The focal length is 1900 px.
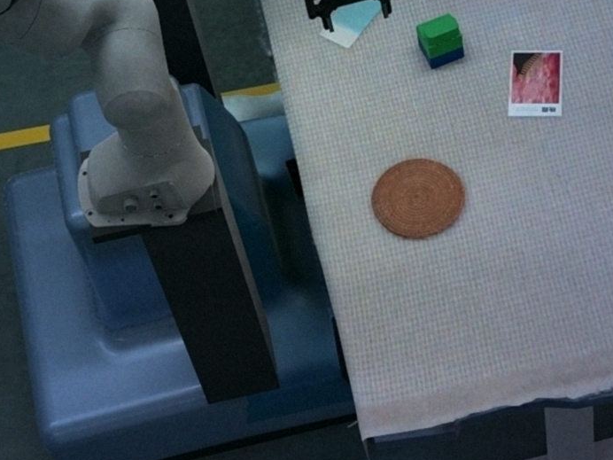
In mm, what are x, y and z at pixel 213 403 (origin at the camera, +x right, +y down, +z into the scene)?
(-177, 330, 3613)

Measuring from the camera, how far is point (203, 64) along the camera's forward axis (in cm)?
354.3

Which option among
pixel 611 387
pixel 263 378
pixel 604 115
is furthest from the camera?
pixel 263 378

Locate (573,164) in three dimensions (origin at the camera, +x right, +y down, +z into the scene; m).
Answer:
(0.454, -0.111, 3.237)

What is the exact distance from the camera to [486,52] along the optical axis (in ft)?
11.11

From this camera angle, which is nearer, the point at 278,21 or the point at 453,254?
the point at 453,254

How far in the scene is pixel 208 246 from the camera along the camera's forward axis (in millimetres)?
3141

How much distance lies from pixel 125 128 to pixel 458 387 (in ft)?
2.32

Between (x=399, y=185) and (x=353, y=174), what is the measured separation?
88mm

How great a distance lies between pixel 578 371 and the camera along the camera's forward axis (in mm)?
3029

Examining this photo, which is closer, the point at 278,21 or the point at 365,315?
the point at 365,315

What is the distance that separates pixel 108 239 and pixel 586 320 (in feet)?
2.56

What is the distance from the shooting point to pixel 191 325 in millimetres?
3339

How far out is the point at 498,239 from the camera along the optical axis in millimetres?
3179

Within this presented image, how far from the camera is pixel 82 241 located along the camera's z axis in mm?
3414

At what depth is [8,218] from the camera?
390.1 cm

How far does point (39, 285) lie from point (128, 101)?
1.15 metres
